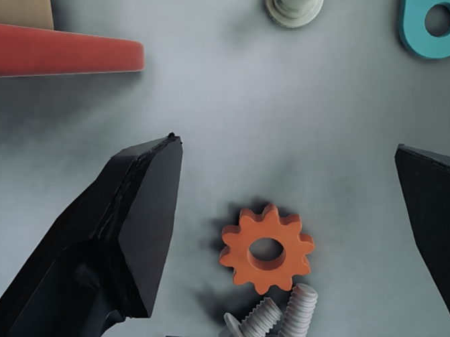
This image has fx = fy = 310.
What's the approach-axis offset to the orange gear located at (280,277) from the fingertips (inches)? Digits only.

0.8

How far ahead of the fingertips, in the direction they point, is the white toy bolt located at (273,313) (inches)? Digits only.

0.4

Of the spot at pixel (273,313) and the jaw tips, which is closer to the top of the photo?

the jaw tips

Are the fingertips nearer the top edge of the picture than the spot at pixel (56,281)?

yes

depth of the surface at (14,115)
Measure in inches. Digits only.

6.8

